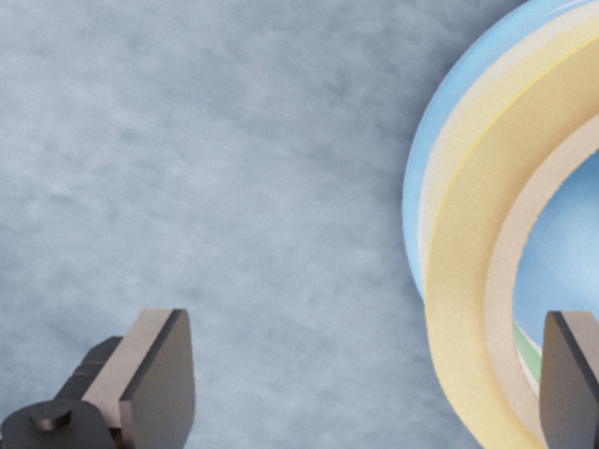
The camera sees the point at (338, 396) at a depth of 24.7 centimeters.
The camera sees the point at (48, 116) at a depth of 23.4 centimeters.
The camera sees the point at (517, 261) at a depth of 16.9 centimeters.
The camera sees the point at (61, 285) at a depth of 24.6 centimeters.
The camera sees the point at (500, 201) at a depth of 16.6 centimeters.
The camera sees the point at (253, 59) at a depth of 22.5 centimeters.
